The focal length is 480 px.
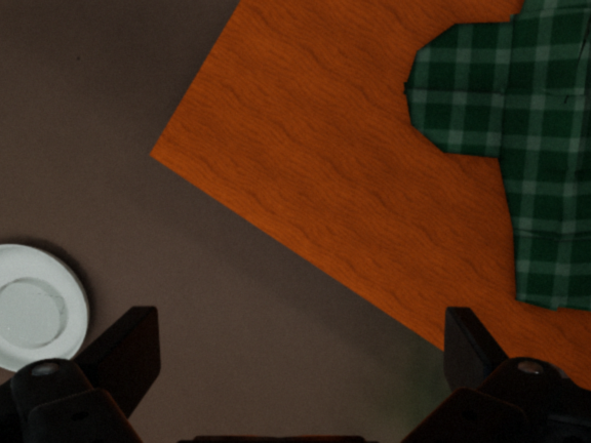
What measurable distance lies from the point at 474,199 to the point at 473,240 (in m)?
0.05

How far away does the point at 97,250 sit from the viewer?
0.67 m

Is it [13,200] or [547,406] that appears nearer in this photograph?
[547,406]

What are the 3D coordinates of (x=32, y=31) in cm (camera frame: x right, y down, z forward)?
(-32.2, -23.4, 62.0)

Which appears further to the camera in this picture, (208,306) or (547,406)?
(208,306)

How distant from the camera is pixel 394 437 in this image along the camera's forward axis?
2.237 ft

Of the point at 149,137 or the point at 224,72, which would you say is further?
the point at 149,137

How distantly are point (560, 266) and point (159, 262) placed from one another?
0.49 metres

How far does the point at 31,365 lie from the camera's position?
104mm

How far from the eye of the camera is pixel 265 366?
681mm

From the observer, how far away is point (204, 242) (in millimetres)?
653

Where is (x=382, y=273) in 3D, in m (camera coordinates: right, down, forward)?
(0.098, 0.059, 0.541)

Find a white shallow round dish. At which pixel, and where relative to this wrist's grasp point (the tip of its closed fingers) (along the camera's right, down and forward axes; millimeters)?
[32, 303], offset (-362, 79, 536)

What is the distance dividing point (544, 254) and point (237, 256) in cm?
37.5

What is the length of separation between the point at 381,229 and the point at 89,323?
43.6 cm

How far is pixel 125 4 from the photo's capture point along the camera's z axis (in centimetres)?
60.0

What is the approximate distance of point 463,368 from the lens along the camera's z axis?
0.12 m

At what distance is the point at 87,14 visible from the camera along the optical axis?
608mm

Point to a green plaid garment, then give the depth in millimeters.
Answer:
(588, 72), 433 millimeters
